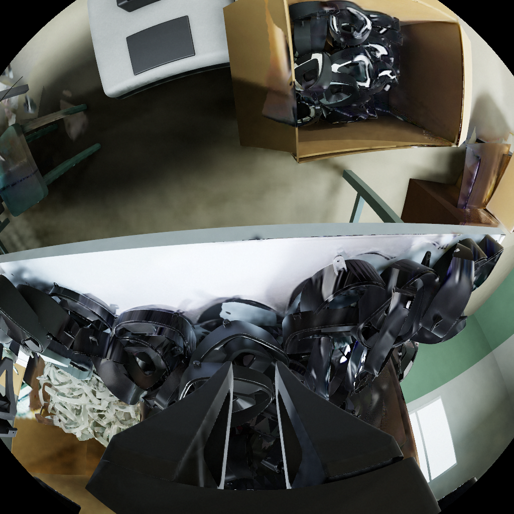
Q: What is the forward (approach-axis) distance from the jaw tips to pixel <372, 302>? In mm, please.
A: 124 millimeters
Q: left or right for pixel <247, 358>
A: left
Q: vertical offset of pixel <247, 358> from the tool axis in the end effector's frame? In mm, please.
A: down by 203 millimeters
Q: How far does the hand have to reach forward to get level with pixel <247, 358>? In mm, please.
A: 258 millimeters
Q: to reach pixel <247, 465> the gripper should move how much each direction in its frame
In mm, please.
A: left by 13 millimeters / down by 308 millimeters / forward by 72 millimeters
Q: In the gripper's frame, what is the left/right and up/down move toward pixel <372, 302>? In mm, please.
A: right by 142 millimeters / down by 24 millimeters
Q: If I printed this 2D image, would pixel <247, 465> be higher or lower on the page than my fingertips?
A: lower
